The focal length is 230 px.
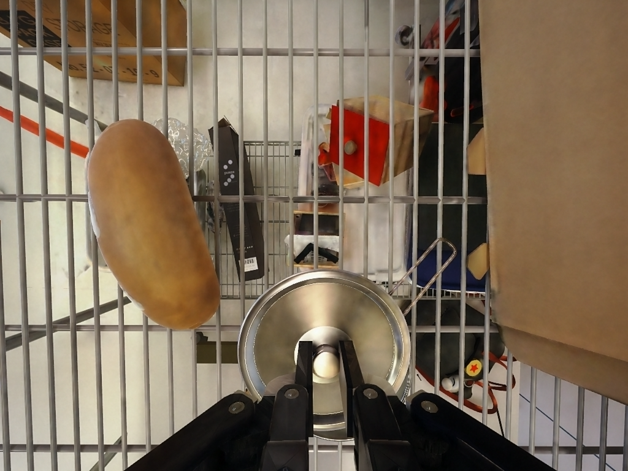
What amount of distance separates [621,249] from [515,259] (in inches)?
1.85

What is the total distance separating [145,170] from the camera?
0.13 metres

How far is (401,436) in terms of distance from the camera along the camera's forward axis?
0.215 feet

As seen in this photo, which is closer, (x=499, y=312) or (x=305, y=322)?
(x=305, y=322)

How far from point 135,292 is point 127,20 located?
909 millimetres

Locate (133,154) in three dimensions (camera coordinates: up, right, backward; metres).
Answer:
(0.045, -0.099, -0.125)

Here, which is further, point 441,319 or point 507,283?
point 441,319

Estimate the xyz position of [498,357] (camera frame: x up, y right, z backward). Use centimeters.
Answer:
(-43.1, 65.2, -80.4)

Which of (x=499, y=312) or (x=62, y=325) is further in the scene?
(x=62, y=325)

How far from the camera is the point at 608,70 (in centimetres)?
12.1

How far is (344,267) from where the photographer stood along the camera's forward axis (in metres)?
0.61

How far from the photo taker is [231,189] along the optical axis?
650 millimetres

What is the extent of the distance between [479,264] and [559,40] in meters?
0.15

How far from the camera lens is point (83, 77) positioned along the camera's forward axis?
87.3 cm

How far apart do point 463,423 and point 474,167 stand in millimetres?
174

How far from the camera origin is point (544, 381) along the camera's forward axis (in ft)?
2.67

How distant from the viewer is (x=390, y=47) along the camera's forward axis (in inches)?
7.10
